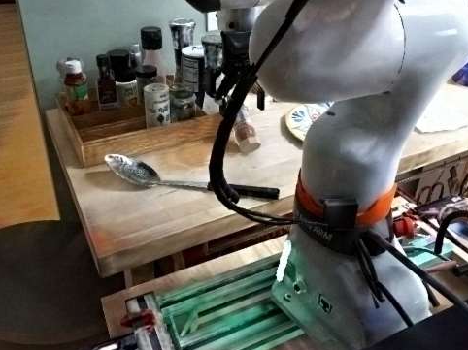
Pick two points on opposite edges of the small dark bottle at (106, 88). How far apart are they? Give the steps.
Real span ≈ 9.5 cm
Endpoints: (103, 66), (109, 109)
Apparent span = √((109 − 103)² + (109 − 66)²) = 43 px
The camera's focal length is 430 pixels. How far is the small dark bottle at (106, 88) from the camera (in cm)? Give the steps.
Distance from the camera = focal length × real span ÷ apparent span = 430 × 9.5 ÷ 43 = 95.0 cm
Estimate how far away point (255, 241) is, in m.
1.101
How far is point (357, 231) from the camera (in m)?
0.486
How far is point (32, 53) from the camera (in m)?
0.966
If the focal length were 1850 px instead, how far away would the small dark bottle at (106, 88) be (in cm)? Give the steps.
Distance from the camera = focal length × real span ÷ apparent span = 1850 × 9.5 ÷ 43 = 408.7 cm
